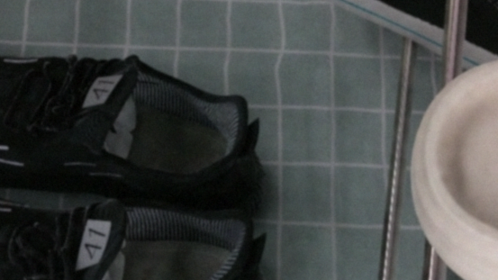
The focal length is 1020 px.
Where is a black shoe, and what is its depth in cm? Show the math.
Position in the image: (133, 136)
Edge pixels: (73, 193), (90, 56)
Apparent span = sqrt((90 - 73)^2 + (193 - 56)^2) = 138 px
True span: about 10.0 cm
Distance = focal length * true span / apparent span = 1020 * 10.0 / 138 = 73.9 cm
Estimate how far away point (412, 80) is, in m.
0.70
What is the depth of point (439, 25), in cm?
68.2
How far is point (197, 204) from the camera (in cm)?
69.1
